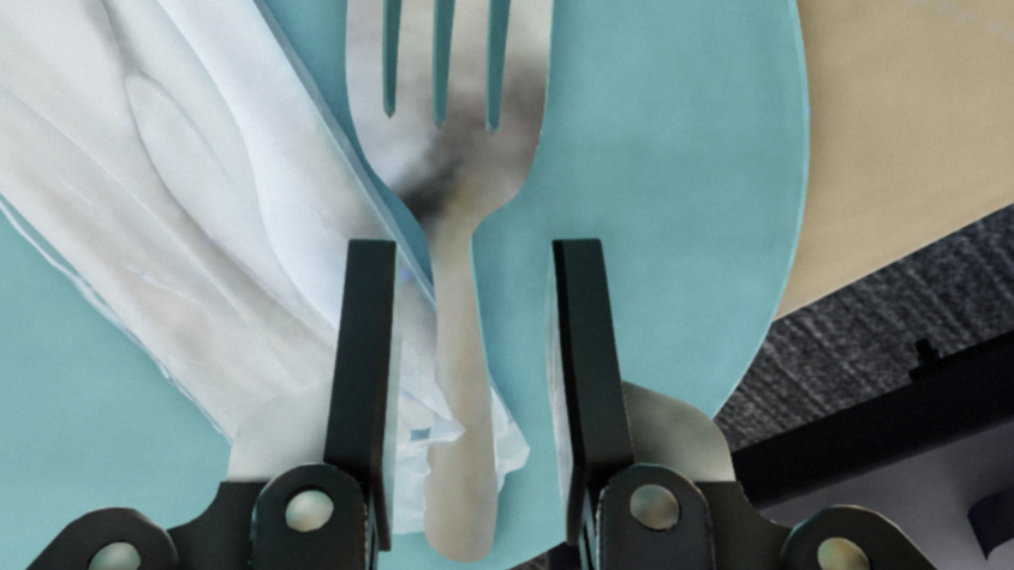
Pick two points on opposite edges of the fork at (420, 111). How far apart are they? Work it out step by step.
Actual size ≈ 2.4 cm
Edge pixels: (349, 107), (544, 120)
Size in pixels = √((544 - 349)² + (120 - 107)²) = 195 px
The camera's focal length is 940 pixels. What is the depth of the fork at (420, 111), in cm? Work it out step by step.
Depth = focal length · actual size / size in pixels = 940 · 2.4 / 195 = 11.6 cm
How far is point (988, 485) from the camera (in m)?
0.24
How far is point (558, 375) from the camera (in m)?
0.12
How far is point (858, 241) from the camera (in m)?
0.17
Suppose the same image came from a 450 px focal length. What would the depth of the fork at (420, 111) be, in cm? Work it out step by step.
Depth = focal length · actual size / size in pixels = 450 · 2.4 / 195 = 5.5 cm
